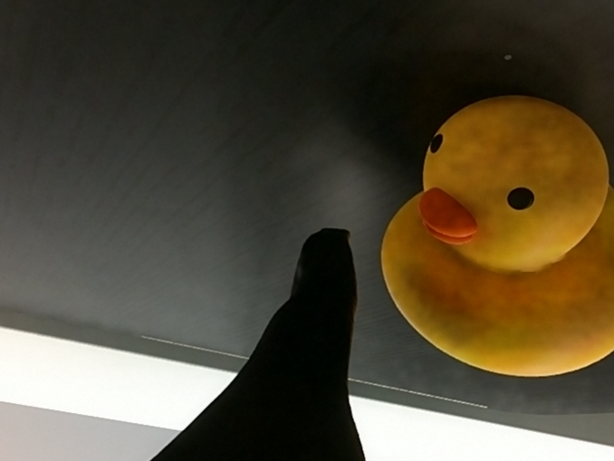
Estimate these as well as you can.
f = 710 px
- fingertips to the spot at (406, 350) along approach axis: 6.4 inches.
- Hand cam up/down from the tool axis for the spot at (406, 350): Down.
